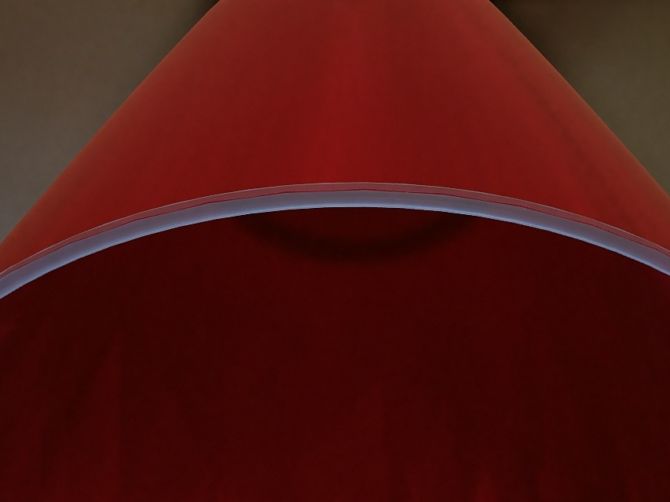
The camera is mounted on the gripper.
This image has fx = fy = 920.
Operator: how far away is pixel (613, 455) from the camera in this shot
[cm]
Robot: ~10.8 centimeters
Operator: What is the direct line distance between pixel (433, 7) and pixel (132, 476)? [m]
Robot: ~0.065 meters
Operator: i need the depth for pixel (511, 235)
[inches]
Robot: ~5.6 inches
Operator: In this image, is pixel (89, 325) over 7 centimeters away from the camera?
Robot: yes
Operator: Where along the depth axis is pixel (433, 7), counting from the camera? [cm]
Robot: ~9.3 centimeters
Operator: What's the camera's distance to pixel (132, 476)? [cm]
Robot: ~11.3 centimeters
